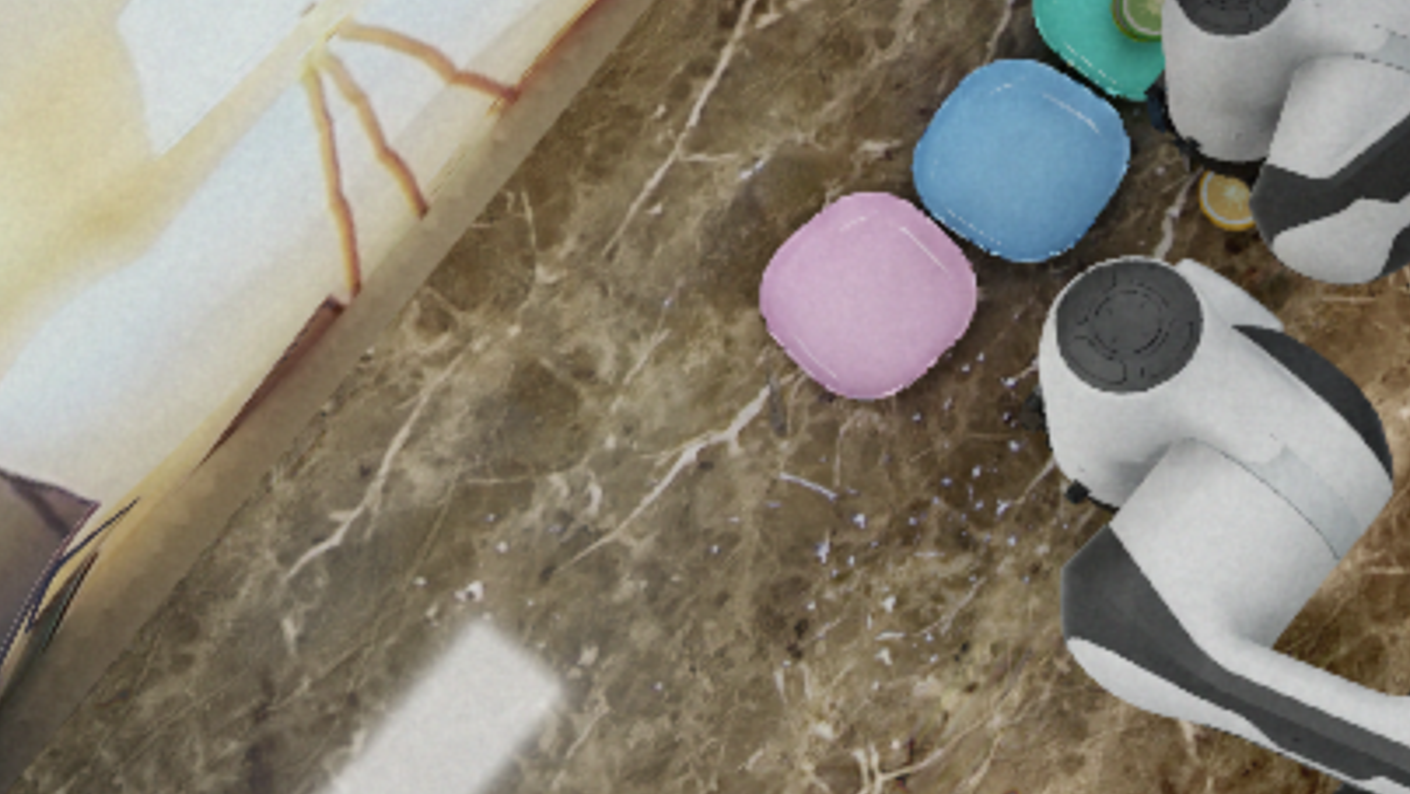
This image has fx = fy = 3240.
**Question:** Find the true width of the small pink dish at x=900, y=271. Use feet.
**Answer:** 0.4 ft, roughly.

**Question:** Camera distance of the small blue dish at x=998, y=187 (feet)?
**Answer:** I'd say 7.2 ft.

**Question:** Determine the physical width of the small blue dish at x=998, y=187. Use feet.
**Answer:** 0.4 ft

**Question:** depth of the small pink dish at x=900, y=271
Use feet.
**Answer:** That's 7.2 ft.

